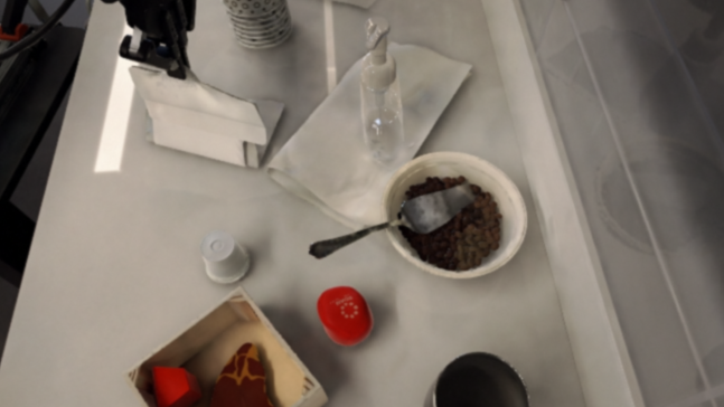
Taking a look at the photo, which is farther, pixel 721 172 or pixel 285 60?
pixel 285 60

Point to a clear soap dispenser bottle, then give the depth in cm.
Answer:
(377,106), 62.9 cm

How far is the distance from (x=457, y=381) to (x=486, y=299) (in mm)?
106

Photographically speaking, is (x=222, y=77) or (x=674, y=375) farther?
(x=222, y=77)

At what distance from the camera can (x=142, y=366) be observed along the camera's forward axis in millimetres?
525

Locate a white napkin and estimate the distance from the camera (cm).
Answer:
[245,139], 68.6 cm

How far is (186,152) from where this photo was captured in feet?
2.37

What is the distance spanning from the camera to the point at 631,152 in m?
0.43

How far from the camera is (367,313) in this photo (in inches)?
21.83

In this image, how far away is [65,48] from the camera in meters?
0.88

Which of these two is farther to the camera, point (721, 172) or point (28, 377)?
point (28, 377)

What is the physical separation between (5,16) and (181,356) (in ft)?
1.98

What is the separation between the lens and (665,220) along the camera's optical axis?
0.39 metres

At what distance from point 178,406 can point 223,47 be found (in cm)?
50.6

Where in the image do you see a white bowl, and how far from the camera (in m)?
(391, 193), 0.615 m

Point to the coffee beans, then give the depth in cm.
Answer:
(486,219), 62.0 cm

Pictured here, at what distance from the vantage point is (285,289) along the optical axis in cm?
62.0

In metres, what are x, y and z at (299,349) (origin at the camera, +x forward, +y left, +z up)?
(0.584, 0.066, -0.154)

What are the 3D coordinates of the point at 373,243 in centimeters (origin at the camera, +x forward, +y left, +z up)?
(64.3, -1.3, -4.6)

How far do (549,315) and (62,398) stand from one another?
0.51 meters

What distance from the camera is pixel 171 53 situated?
0.60 m
